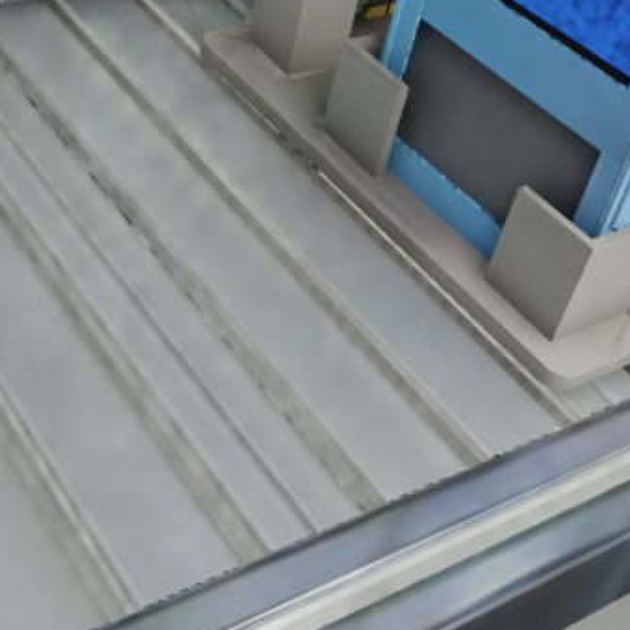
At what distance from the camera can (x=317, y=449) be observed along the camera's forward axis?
37.6 centimetres

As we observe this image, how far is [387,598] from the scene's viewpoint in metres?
0.33

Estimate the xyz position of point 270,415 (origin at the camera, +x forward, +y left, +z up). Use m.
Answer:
(0.365, 0.013, -0.030)

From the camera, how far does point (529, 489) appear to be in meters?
0.37

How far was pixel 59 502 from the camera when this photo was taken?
0.34 meters

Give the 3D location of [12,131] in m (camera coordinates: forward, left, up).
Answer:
(0.443, 0.113, 0.068)

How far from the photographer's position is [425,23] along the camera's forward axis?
43.0 cm

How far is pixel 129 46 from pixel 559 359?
22.6cm

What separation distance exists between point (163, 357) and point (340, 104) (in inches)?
5.43

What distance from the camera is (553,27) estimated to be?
0.39m

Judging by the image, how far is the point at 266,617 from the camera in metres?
0.32

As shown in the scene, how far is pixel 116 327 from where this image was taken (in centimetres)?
37.8
